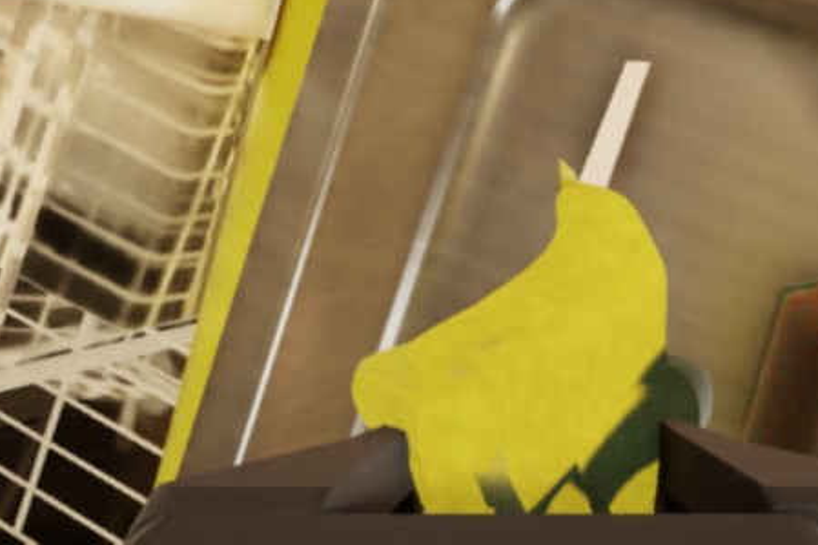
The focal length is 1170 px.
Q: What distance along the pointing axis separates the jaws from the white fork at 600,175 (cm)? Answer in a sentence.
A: Projected onto the approach axis, the distance from the fingertips to the white fork at 600,175 comes to 13.9 centimeters.
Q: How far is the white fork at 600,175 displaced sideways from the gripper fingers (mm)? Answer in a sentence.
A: For the fingers to line up with the white fork at 600,175, the hand should shift 19 millimeters right.
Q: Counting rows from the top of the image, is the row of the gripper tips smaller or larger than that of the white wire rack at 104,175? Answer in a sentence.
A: The row number is larger for the gripper tips.
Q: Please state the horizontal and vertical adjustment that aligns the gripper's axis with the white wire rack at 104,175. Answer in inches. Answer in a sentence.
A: The sideways and vertical offset from the gripper's axis to the white wire rack at 104,175 is 8.1 inches left and 2.1 inches down.
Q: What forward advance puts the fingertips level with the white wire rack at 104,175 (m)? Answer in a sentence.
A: Projected onto the approach axis, the distance from the fingertips to the white wire rack at 104,175 comes to 0.366 meters.
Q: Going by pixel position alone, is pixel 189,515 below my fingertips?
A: Yes.
